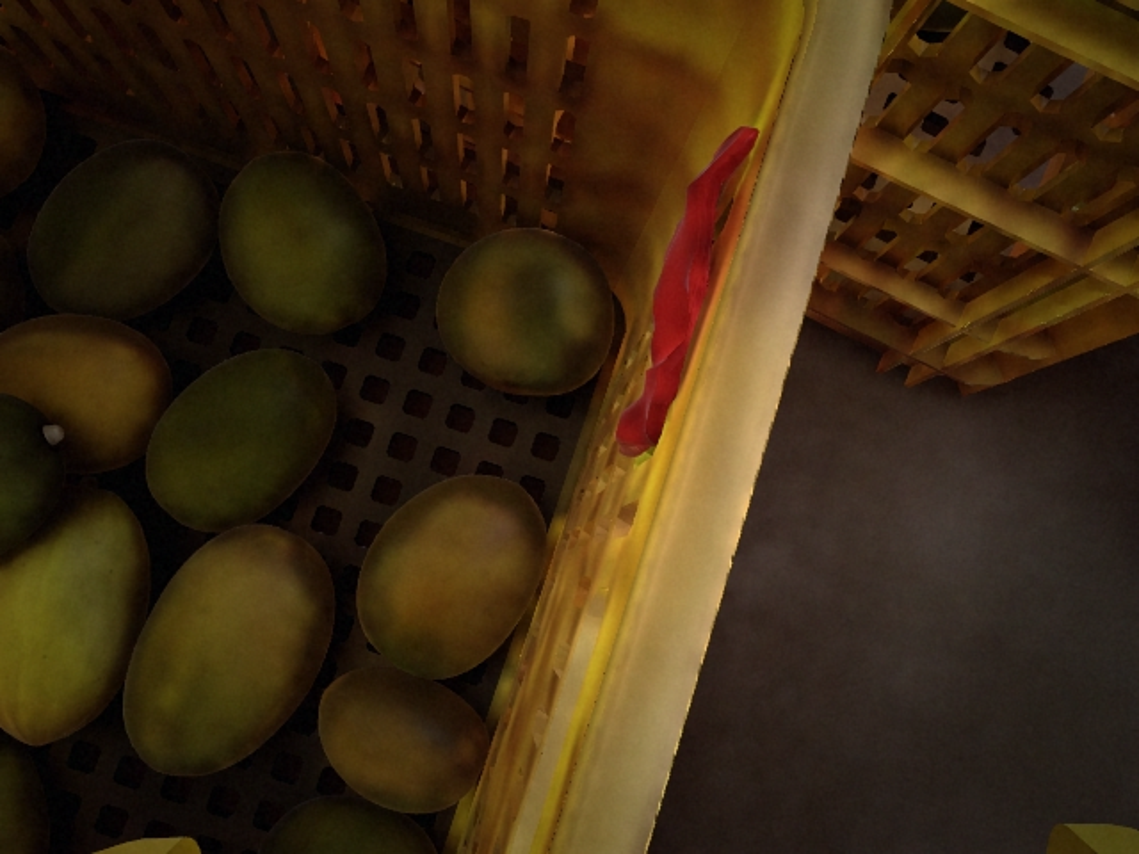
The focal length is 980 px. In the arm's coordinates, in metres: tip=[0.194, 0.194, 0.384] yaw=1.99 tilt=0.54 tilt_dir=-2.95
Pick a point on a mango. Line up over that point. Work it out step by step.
Mango: pixel (524, 317)
Going straight down, the gripper lands at: (519, 631)
Offset right in the picture ~ 0.002 m
Offset up in the picture ~ 0.115 m
Picture right, in the arm's axes = (cos(yaw), sin(yaw)) = (cos(1.99), sin(1.99)) = (-0.407, 0.913)
Picture up, in the arm's axes = (-sin(yaw), cos(yaw)) = (-0.913, -0.407)
Move = offset right * picture right + offset up * picture up = 0.002 * (-0.407, 0.913) + 0.115 * (-0.913, -0.407) = (-0.106, -0.045) m
Goal = tip + move = (0.194, 0.194) + (-0.106, -0.045) = (0.088, 0.149) m
Distance to move = sqrt((-0.106)**2 + (-0.045)**2) = 0.115 m
Already lined up (within 0.02 m)? 0.115 >= 0.02, so no
